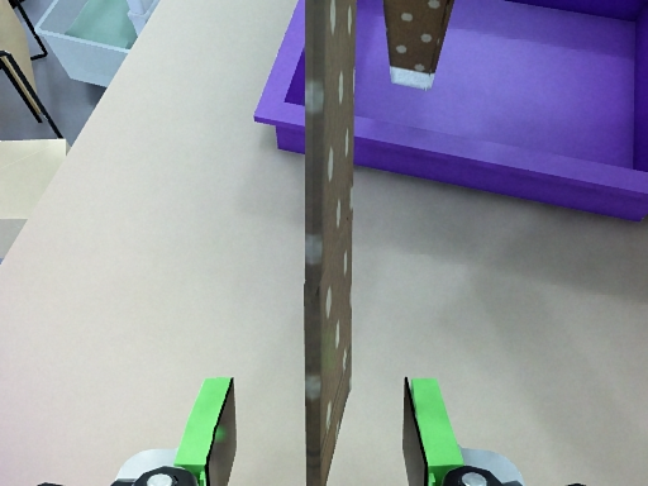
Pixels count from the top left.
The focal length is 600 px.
I'm the arm. In my wrist camera, how far is the spot at pixel column 100, row 437 above or below where I'm pointing (centimetres)? down 19.2
My fingers vs the spot at pixel column 117, row 330: how far apart, left to right (centimetres)? left 17.4
Please say whether the spot at pixel column 128, row 319 lies to the right of the robot's hand. No
Determine the axial distance between the fingertips and the spot at pixel column 117, row 330. [centimetres] Digits only. 32.2
